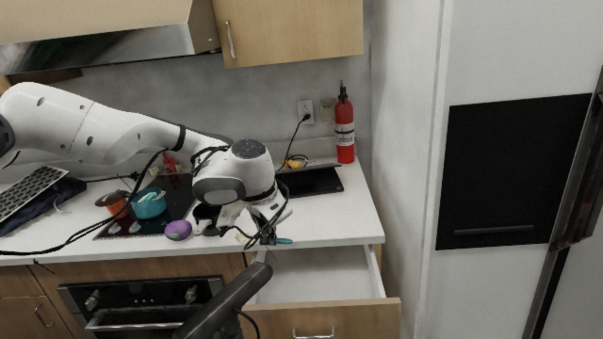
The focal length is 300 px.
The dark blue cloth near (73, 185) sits 1349 mm from the camera.
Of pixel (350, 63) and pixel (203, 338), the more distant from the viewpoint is pixel (350, 63).
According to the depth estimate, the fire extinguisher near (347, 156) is 1376 mm from the camera.
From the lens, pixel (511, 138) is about 618 mm away.
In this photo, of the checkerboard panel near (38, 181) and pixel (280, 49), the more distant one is the checkerboard panel near (38, 181).
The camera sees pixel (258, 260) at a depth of 1021 mm.
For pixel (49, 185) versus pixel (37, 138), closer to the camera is pixel (37, 138).
